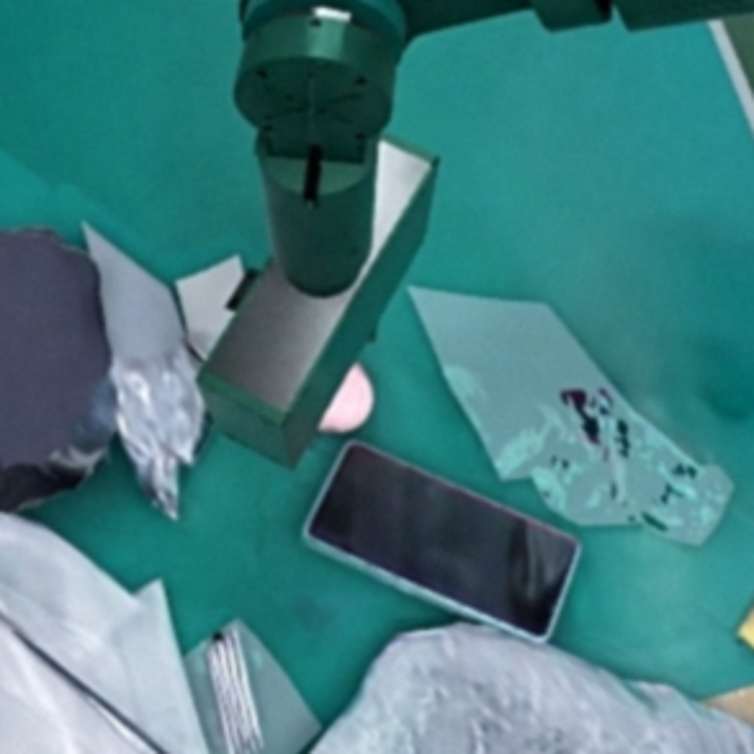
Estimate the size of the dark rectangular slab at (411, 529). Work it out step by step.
Real size ≈ 16.2 cm
Endpoints: (321, 489), (563, 596)
Apparent size = √((563 - 321)² + (596 - 489)²) = 265 px
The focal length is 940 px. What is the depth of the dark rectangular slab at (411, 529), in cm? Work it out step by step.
Depth = focal length × real size / apparent size = 940 × 16.2 / 265 = 57.5 cm
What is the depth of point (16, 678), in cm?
51.6
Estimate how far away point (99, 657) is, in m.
0.533
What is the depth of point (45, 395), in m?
0.557
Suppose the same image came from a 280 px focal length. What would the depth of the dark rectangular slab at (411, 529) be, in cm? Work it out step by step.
Depth = focal length × real size / apparent size = 280 × 16.2 / 265 = 17.1 cm
